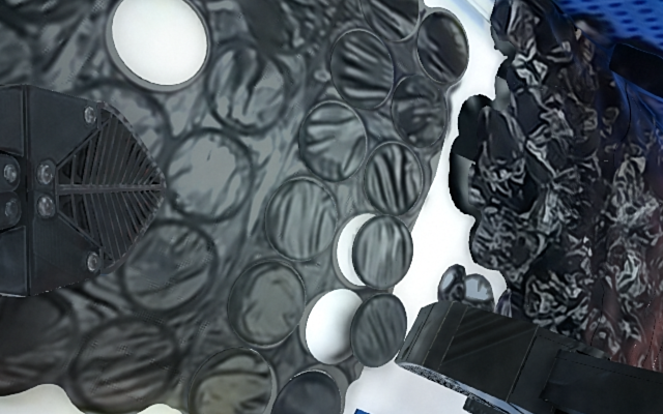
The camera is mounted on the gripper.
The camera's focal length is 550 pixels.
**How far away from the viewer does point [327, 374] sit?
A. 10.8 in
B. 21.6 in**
A.

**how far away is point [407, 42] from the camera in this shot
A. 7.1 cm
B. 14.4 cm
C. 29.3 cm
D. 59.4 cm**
C.

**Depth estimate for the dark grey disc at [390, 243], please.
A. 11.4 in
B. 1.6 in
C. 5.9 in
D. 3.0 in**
A.

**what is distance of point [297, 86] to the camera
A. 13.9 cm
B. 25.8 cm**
B.

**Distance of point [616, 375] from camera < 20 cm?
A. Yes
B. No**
A.

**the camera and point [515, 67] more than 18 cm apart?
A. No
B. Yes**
B.

